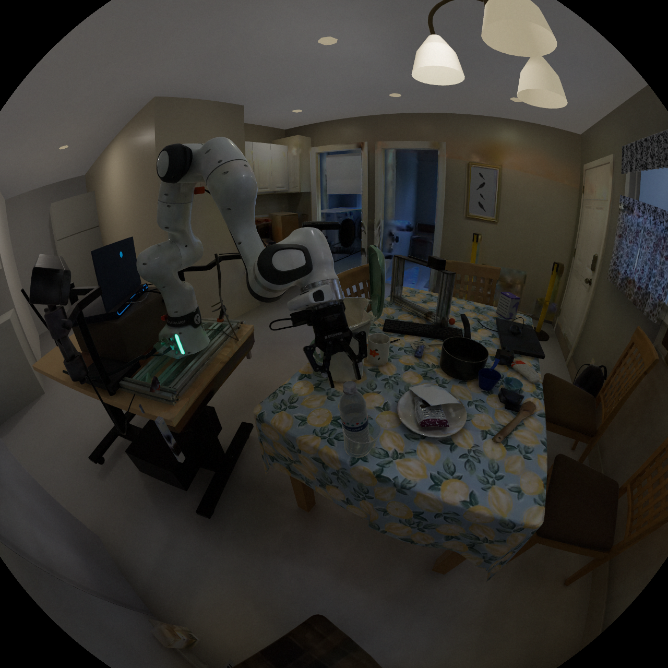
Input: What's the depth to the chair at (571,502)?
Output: About 65.3 centimetres.
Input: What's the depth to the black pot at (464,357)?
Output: About 105.9 centimetres.
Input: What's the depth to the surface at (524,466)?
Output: About 58.0 centimetres.
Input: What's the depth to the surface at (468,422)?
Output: About 75.6 centimetres.
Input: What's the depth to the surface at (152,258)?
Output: About 66.0 centimetres.
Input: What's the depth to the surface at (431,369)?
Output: About 100.7 centimetres.
